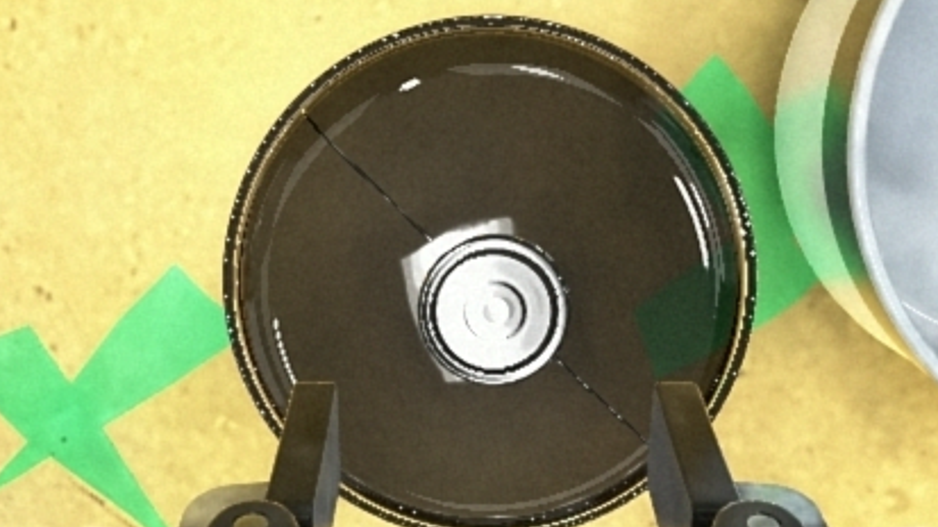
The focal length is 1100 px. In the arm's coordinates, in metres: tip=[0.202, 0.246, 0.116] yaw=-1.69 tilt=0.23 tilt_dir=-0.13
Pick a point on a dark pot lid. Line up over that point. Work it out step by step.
Dark pot lid: at (491, 187)
Where the gripper would land: (488, 371)
Error right in the image ≈ 0.001 m
Error up in the image ≈ 0.036 m
Image right, in the arm's axes = (cos(yaw), sin(yaw)) = (cos(-1.69), sin(-1.69)) = (-0.119, -0.993)
Image up, in the arm's axes = (-sin(yaw), cos(yaw)) = (0.993, -0.119)
Move = error right × image right + error up × image up = 0.001 × (-0.119, -0.993) + 0.036 × (0.993, -0.119) = (0.036, -0.005) m
New position = tip + move = (0.202, 0.246) + (0.036, -0.005) = (0.238, 0.241) m
Distance to move = √(0.036² + (-0.005)²) = 0.036 m
Lined up already (within 0.02 m)? 0.036 ≥ 0.02, so no
